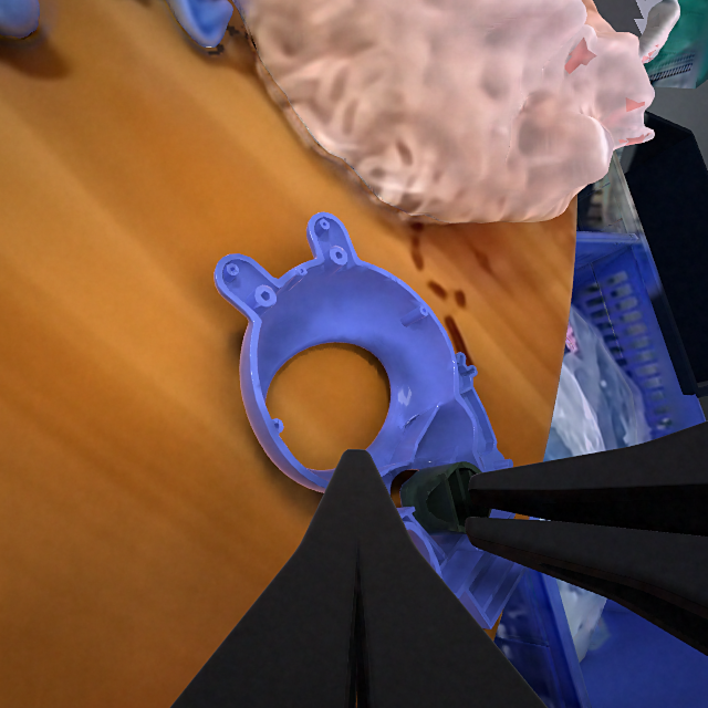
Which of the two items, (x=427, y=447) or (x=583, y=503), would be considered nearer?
(x=583, y=503)

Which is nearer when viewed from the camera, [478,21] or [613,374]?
[478,21]

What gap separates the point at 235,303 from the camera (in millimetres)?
112

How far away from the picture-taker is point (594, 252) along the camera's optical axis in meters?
1.093

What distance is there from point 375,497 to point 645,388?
47.24 inches

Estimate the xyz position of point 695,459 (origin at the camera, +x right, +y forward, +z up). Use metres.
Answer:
(0.057, 0.087, -0.018)

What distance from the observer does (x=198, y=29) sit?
15.0cm

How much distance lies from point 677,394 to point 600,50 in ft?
3.444

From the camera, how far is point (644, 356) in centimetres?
110.6

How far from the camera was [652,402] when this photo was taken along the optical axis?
1.099 m

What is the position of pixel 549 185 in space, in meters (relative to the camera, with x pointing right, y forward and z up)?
(0.066, 0.177, 0.057)

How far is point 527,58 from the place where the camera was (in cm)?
15.6

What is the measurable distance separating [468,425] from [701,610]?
0.225ft

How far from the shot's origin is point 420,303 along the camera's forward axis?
14.4 cm

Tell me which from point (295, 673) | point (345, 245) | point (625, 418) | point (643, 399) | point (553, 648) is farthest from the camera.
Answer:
point (643, 399)

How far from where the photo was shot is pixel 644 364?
1107mm

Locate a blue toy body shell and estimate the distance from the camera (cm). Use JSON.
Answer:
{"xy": [374, 304], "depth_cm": 14.9}

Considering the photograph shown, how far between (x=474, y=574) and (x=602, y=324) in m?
1.182
